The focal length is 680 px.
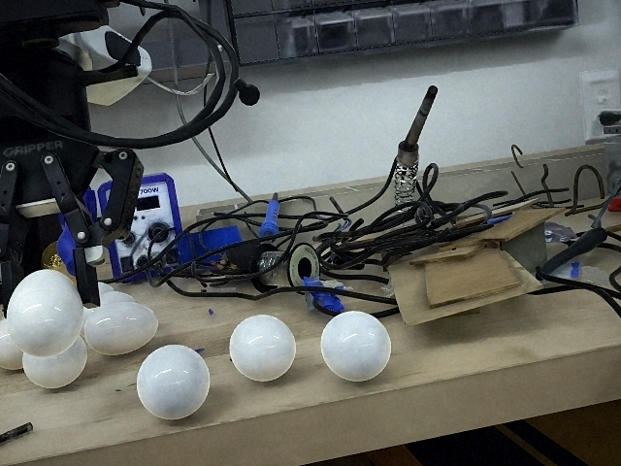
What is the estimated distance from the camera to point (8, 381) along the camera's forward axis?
22.33 inches

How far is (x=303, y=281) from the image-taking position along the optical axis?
0.71 metres

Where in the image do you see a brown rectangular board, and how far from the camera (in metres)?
(469, 274), 0.549 metres

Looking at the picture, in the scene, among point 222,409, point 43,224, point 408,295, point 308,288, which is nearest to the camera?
point 222,409

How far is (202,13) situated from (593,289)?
69.4 centimetres

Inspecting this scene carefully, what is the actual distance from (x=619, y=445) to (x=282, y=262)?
0.36 m

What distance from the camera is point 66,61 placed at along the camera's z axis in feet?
1.57

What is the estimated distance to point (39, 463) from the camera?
0.41m

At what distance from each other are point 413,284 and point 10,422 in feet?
1.07

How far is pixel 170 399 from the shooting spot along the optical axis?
1.339 feet

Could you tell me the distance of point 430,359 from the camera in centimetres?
47.1

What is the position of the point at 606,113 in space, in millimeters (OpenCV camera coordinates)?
(535, -216, 1216)

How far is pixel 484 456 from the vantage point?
62.2 centimetres

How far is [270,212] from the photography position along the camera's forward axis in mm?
968

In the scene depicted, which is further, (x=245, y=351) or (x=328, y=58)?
(x=328, y=58)

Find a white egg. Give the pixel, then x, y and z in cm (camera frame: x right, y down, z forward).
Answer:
(44, 319), at (-16.0, 5.2, 41.2)

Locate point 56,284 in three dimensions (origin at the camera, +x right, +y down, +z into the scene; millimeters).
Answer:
(-159, 32, 429)

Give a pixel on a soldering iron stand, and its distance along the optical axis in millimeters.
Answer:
(408, 156), 880 millimeters

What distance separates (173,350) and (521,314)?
11.08 inches

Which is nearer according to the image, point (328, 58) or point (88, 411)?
point (88, 411)
